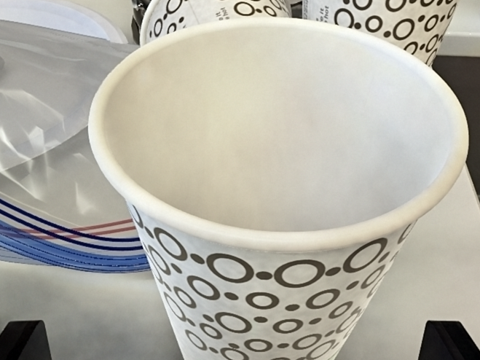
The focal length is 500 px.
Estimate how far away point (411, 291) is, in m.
0.22
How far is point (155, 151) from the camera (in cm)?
15.3
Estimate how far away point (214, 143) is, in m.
0.17
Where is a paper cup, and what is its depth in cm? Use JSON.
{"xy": [329, 172], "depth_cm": 17.2}
